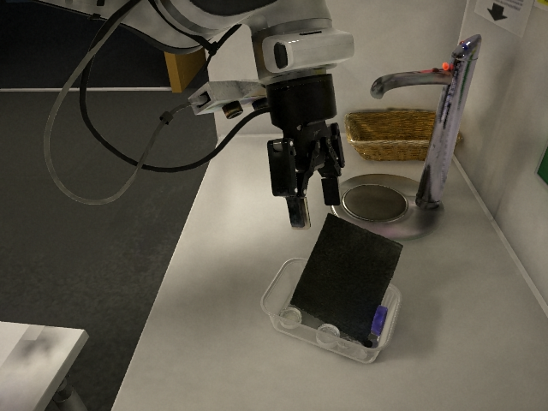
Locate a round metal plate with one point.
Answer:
(389, 208)

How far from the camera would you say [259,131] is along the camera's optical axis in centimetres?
104.9

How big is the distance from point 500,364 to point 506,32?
0.542 meters

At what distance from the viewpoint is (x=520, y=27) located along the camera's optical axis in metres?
0.634

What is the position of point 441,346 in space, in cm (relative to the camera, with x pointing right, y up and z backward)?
(22.2, -18.6, -52.3)

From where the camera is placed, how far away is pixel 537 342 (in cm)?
52.2

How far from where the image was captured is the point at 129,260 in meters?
2.001

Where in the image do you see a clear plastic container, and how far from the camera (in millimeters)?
(290, 278), 599 millimeters

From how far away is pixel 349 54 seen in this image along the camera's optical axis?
14.24 inches

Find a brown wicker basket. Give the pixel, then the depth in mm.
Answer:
(362, 130), 1009 mm

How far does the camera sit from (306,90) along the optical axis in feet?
1.337

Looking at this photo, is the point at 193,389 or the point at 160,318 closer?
the point at 193,389

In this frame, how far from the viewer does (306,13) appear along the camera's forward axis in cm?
38.5

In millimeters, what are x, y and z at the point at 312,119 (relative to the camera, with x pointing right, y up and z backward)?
(40, 90, -415)

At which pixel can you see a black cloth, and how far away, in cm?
(353, 265), 55.6 cm

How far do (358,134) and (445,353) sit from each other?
61.8 centimetres

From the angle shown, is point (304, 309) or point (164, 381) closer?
point (164, 381)

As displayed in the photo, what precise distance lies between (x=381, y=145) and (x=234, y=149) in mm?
362

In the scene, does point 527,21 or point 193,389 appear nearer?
point 193,389

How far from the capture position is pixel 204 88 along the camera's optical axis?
1.371 feet

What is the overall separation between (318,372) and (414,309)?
0.176m
